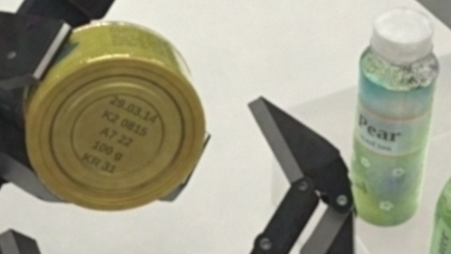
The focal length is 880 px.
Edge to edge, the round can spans 0.07 metres.
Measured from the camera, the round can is 0.36 metres away.
